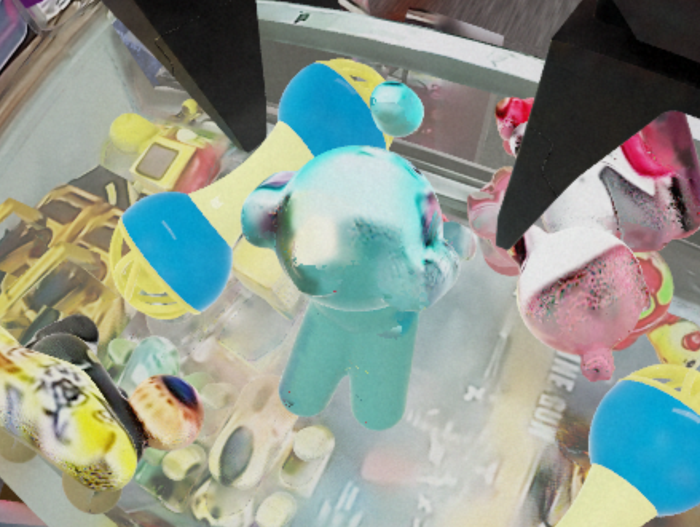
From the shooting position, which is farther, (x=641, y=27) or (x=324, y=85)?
(x=324, y=85)

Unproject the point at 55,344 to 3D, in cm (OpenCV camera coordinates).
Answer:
(-14.7, 4.0, 21.7)

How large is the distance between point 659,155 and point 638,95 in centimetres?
17.6

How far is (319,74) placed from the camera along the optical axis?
22.7cm

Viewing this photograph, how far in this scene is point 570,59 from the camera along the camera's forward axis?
61 millimetres

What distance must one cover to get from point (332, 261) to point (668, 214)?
6.64 inches

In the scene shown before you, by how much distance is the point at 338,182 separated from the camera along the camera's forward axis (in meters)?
0.135

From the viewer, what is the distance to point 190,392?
8.66 inches

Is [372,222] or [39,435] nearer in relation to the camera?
[372,222]

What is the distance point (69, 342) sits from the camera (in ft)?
0.729

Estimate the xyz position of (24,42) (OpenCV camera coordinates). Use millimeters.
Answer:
(-323, -210, 386)

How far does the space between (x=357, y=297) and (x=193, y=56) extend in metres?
0.083

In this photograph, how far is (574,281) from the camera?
0.177 m

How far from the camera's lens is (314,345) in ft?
0.637

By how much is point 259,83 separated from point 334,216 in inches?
2.21

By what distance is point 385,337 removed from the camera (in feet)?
0.596

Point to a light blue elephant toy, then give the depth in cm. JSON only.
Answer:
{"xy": [365, 318], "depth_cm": 17.5}
